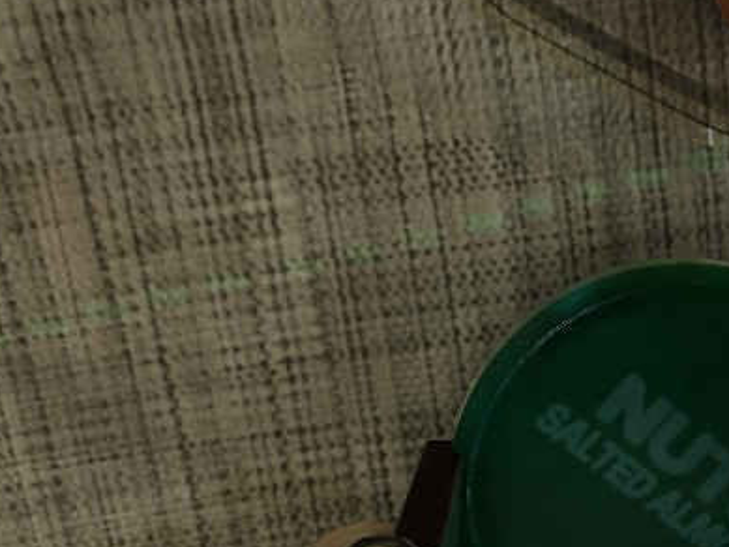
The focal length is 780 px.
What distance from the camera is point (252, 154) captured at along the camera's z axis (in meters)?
0.18

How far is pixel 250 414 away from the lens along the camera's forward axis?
19.2 cm

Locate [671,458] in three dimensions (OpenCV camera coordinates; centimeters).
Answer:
(5.8, 3.4, 13.8)

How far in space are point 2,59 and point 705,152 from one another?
5.87 inches

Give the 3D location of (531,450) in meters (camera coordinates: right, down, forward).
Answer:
(0.032, 0.033, 0.143)

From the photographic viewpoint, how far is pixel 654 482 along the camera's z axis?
0.457 feet

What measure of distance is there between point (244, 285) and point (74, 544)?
0.249ft

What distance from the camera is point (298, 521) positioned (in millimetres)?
197

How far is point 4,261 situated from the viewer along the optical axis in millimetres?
194

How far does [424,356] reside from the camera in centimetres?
18.1

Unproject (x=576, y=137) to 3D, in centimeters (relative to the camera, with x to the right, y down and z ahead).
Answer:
(4.7, -3.0, 16.2)

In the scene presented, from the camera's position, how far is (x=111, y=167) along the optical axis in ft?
0.60

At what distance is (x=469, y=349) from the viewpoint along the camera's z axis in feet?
0.58

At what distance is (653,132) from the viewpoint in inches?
6.21
